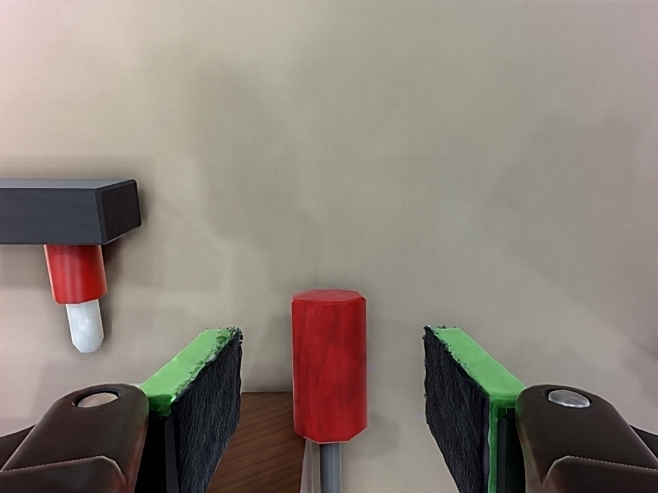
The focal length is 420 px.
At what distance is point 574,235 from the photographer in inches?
5.52

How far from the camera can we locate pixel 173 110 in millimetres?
137

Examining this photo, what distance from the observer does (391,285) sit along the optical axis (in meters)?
0.141

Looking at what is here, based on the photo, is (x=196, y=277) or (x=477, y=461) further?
(x=196, y=277)

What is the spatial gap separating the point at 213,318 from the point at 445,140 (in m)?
0.099

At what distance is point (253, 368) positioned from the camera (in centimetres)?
14.3

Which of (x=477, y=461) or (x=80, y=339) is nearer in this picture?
(x=477, y=461)

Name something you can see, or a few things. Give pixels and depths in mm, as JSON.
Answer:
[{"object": "power bar", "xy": [78, 236], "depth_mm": 116}, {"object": "red octagonal block", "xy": [345, 412], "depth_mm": 108}]

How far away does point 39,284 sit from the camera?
5.56 inches

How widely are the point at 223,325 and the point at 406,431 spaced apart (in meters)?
0.073

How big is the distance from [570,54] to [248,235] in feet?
0.399

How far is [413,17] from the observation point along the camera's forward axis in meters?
0.135

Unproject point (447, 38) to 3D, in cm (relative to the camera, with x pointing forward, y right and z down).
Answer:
(13.5, 3.9, -6.8)

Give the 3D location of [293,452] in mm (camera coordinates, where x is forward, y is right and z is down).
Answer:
(106, -9, 52)

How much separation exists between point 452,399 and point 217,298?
91mm

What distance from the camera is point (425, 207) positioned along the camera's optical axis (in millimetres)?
139

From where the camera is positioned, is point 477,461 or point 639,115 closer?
point 477,461

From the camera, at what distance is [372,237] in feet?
0.460
